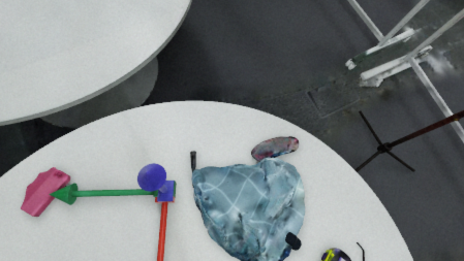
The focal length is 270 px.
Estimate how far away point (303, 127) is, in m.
1.64
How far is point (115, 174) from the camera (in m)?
0.67
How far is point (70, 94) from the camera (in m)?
0.73
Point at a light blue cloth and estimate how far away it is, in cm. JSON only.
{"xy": [274, 205], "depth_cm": 66.1}
